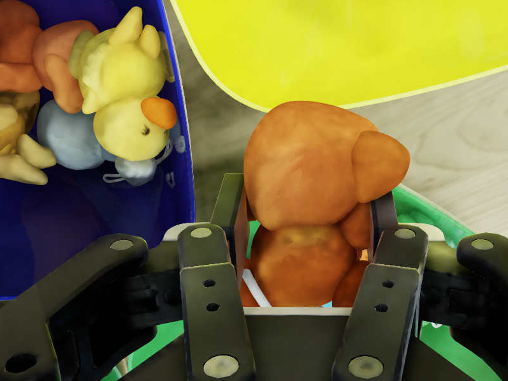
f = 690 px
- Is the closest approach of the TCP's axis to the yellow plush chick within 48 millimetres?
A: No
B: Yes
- A
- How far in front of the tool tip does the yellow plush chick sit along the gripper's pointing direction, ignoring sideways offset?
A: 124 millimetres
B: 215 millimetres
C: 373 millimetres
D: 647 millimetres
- A
